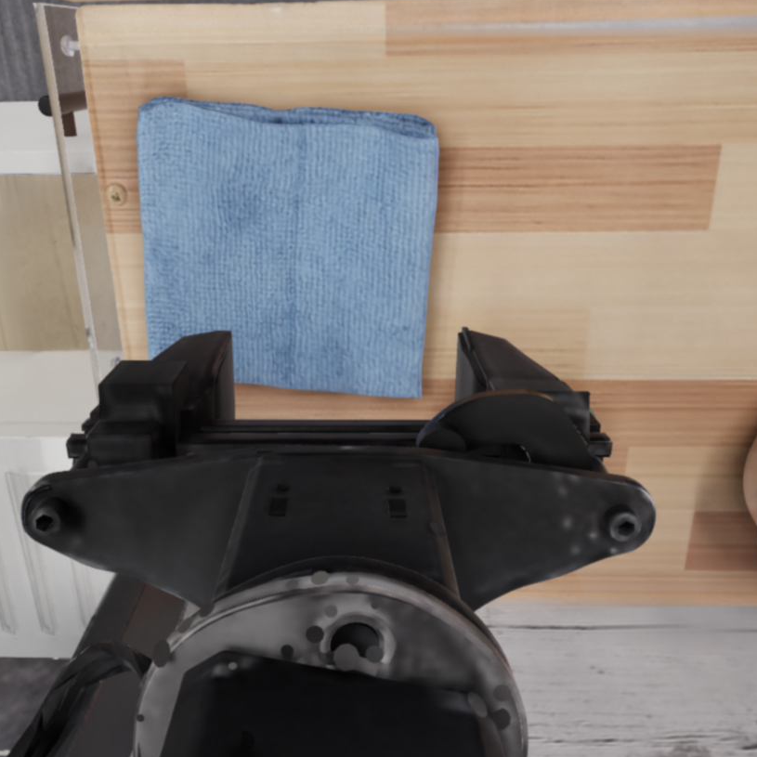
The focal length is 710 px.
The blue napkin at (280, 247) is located 0.093m from the end effector's fingertips.
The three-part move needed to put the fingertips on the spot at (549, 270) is 0.075m right, 0.006m up and 0.095m forward.
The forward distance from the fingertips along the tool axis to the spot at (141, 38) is 0.093m.
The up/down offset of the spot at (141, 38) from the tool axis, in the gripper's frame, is 0.087m up.
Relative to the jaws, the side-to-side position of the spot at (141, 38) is 0.070m left.
